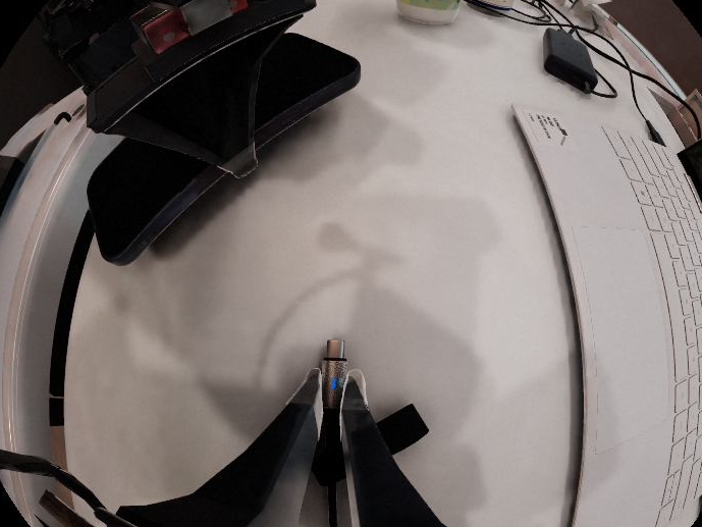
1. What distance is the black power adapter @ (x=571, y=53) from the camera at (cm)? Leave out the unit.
15.7
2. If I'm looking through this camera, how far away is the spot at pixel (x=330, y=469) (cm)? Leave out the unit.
8.3
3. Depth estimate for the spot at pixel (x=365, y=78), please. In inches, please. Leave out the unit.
6.7
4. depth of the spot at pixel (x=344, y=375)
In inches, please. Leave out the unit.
3.9
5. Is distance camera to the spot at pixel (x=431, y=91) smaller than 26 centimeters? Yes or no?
Yes.
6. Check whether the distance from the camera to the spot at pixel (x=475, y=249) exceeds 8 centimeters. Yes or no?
Yes.
